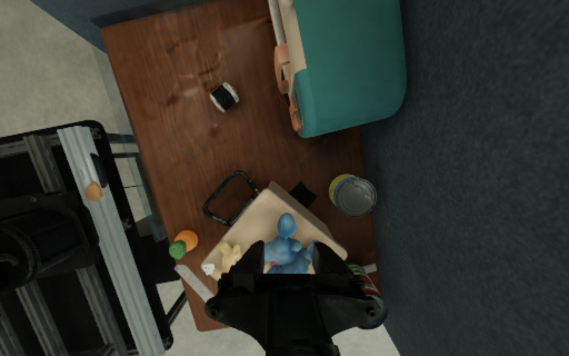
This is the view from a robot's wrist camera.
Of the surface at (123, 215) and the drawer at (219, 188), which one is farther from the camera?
the surface at (123, 215)
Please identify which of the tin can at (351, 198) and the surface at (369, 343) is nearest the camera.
the tin can at (351, 198)
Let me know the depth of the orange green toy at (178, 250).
31.9 centimetres
